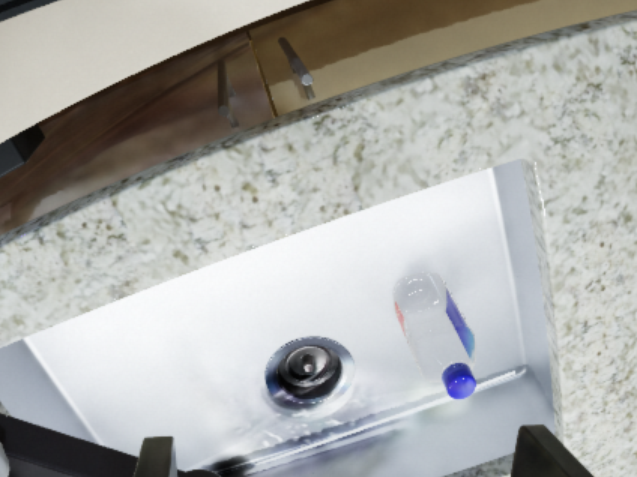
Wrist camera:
depth at the point at <48, 378>:
29.9 inches
the water bottle near <437, 345> camera distance:
25.4 inches
the point at <412, 467> depth beyond the point at <567, 20>:
5.6 inches
nearer of the point at <2, 425> and the point at <586, 386>:
The point at <2, 425>
